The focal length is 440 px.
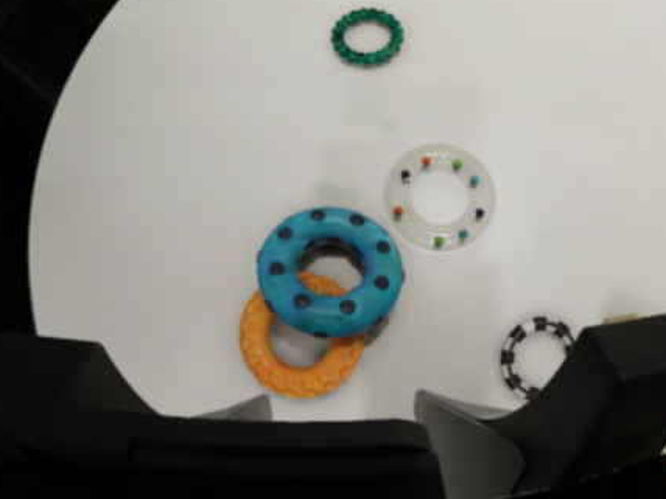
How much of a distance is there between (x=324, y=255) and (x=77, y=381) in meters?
0.28

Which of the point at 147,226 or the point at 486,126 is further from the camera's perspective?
the point at 147,226

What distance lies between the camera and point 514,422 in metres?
0.07

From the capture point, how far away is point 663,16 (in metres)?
0.33

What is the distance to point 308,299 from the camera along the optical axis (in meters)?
0.26

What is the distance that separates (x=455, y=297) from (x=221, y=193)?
0.20 metres

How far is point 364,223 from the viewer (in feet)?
0.98

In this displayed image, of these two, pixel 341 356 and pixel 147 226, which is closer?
pixel 341 356

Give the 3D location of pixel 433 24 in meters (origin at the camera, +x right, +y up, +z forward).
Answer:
(0.091, 0.203, 0.355)

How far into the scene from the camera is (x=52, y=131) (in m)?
0.39

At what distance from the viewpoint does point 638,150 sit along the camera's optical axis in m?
0.31

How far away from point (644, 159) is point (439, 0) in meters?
0.24

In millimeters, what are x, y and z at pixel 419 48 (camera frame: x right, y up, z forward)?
(75, 174, 351)

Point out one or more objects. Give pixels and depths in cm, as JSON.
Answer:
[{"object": "blue ring", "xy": [360, 316], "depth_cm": 26.3}, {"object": "orange ring", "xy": [274, 378], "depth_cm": 28.6}, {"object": "clear ring", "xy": [399, 191], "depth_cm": 30.3}, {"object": "dark green ring", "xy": [391, 25], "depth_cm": 34.8}]

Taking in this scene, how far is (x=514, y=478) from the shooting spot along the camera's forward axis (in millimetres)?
68

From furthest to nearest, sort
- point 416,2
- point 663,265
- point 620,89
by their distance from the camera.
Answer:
point 416,2 > point 620,89 > point 663,265

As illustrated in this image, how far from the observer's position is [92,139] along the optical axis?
0.38 meters

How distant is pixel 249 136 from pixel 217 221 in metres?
0.08
